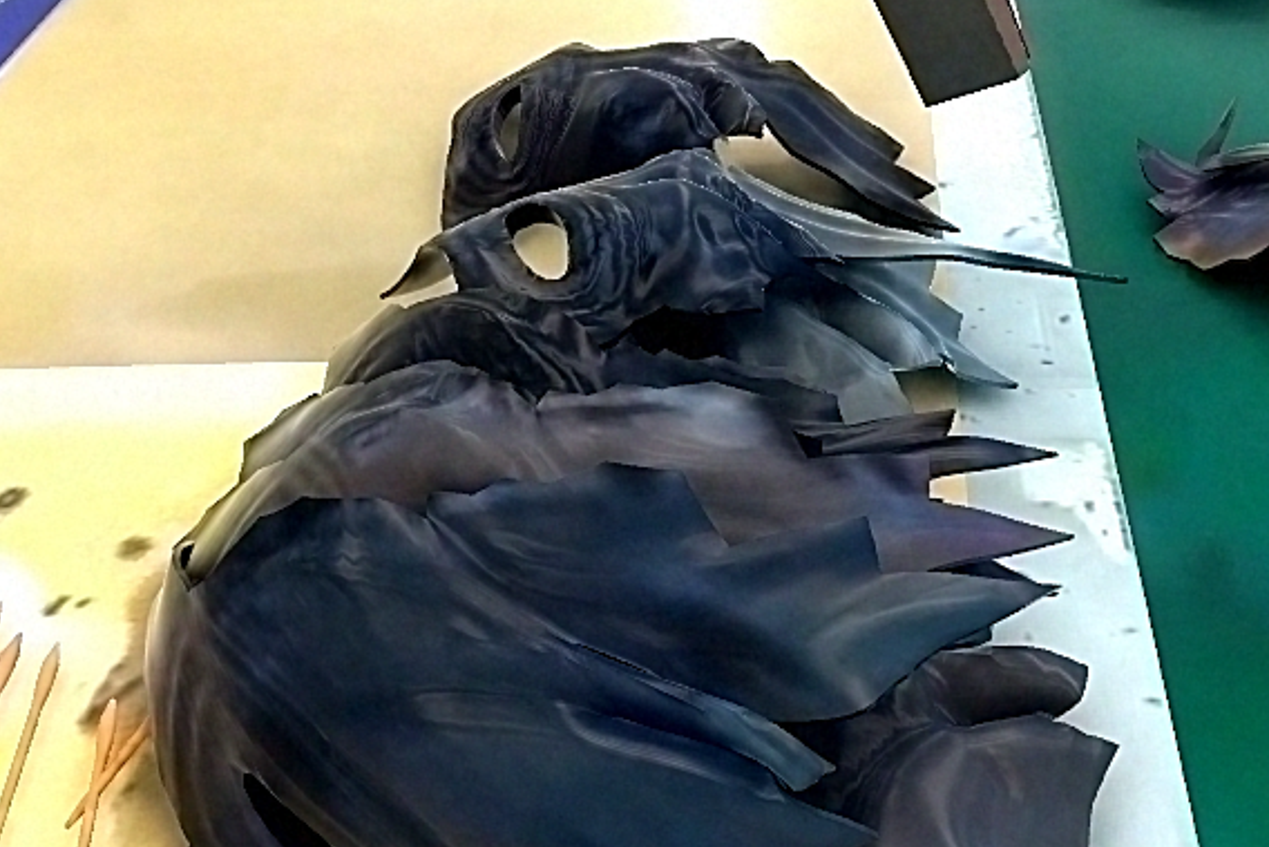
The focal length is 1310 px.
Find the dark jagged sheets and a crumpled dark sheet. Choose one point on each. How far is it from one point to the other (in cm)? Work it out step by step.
Dark jagged sheets: at (530, 640), depth ≈ 19.7 cm
Crumpled dark sheet: at (673, 99), depth ≈ 36.6 cm
Offset in the image plane ≈ 14.8 cm
Depth offset = 36.6 - 19.7 = 16.9 cm
Straight-line distance = √(offset in the image plane² + depth offset²) = √(14.8² + 16.9²) = 22.5 cm
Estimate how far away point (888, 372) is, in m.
0.292
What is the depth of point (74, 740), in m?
0.242
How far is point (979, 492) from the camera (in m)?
0.302
